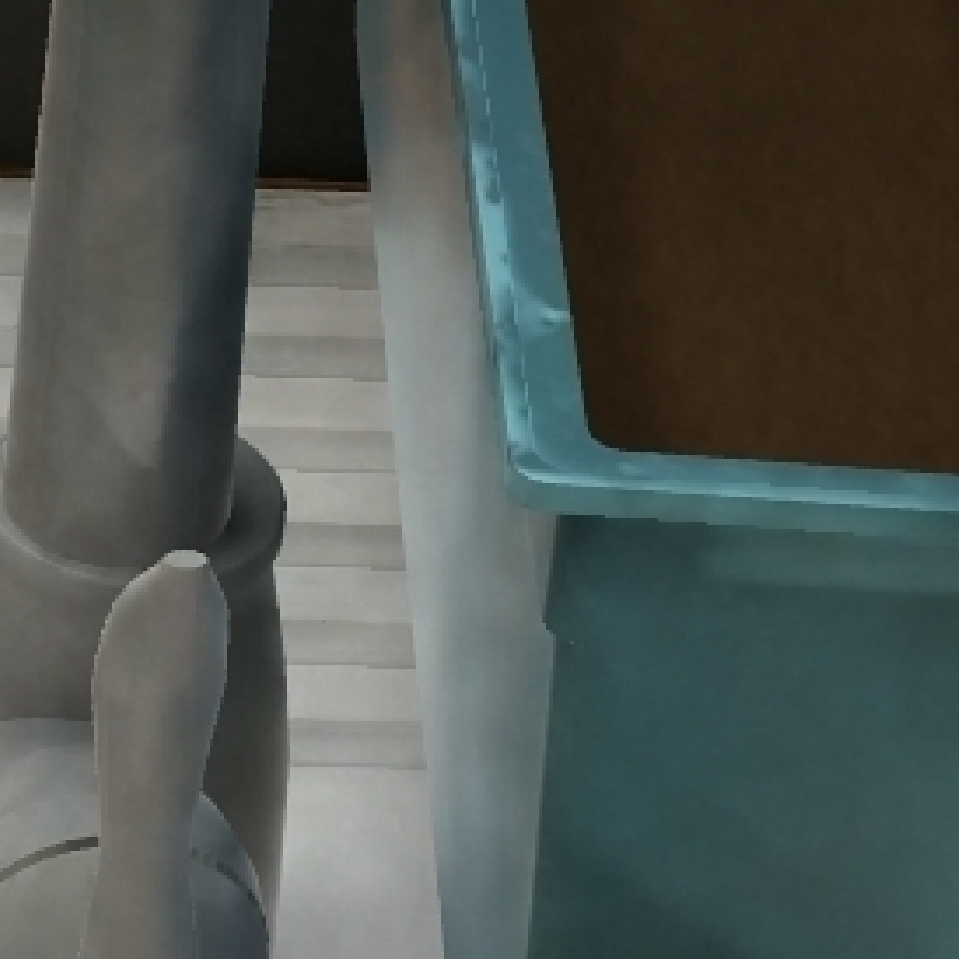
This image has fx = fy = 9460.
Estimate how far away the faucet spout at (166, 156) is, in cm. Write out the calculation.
Physical size ≈ 2.2 cm
Edge pixels: (38, 147), (258, 164)
Size in the image = √((258 - 38)² + (164 - 147)²) = 221 px
Distance from the camera = focal length × physical size / size in the image = 9460 × 2.2 / 221 = 94.2 cm
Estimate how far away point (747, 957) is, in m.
0.867
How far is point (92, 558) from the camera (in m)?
0.961
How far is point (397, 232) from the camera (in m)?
1.020
